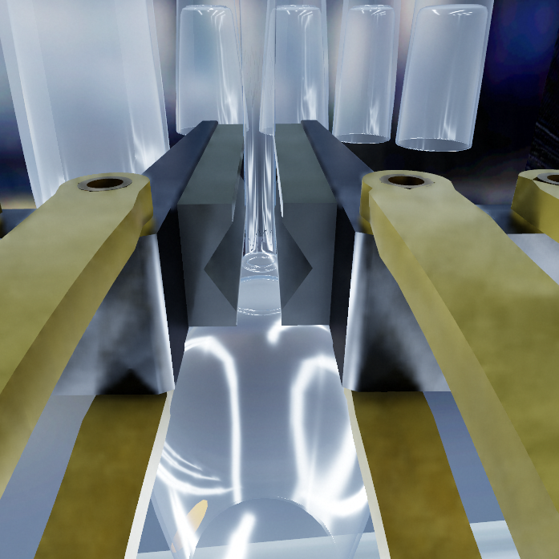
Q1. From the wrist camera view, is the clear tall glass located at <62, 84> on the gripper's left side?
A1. yes

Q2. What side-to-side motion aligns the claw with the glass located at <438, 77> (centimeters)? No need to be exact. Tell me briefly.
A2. Around 18 cm right.

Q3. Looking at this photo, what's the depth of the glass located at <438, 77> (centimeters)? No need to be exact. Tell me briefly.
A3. Roughly 46 cm from the viewpoint.

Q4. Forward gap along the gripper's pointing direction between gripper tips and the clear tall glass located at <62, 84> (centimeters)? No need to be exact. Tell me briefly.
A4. That'd be 6 cm.

